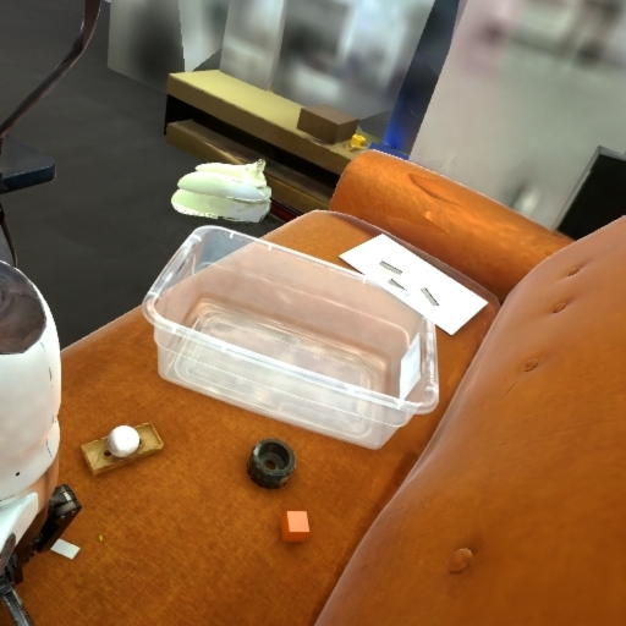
Which is closest to the camera between the white rectangular panel at (373, 250) and the black ridged cylinder at (275, 448)? the black ridged cylinder
Find the distance between the clear plastic storage box at (322, 322) and the camera. (Unit: metres) 0.920 m
From this vantage point, how far off is the shallow rectangular tray at (105, 463) in metres? 0.640 m
